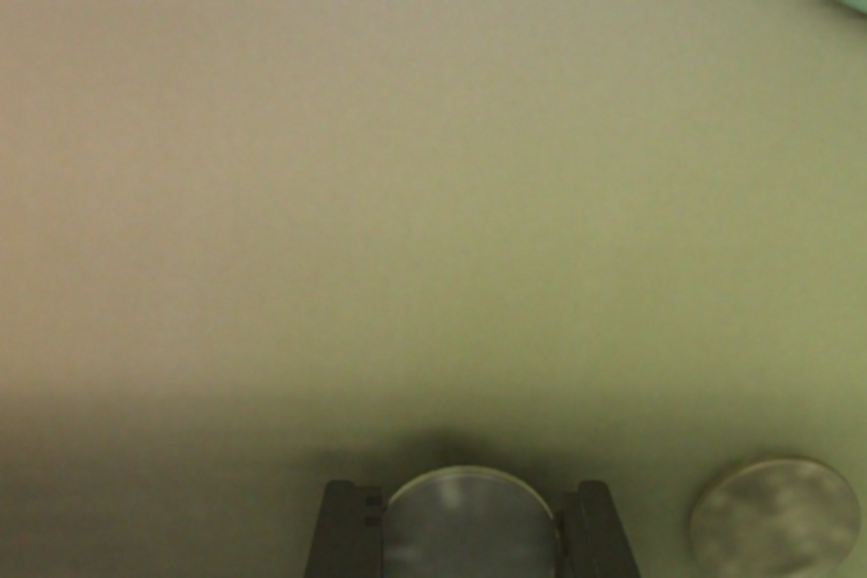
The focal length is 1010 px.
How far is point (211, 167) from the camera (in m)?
0.126
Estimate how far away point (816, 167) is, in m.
0.125
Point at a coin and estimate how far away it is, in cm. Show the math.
Pixel: (748, 537)
Endpoints: (691, 516), (860, 516)
Apparent span = 860 − 691 = 169 px
True span ≈ 2.4 cm
Depth = focal length × true span ÷ apparent span = 1010 × 2.4 ÷ 169 = 14.3 cm
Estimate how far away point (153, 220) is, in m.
0.129
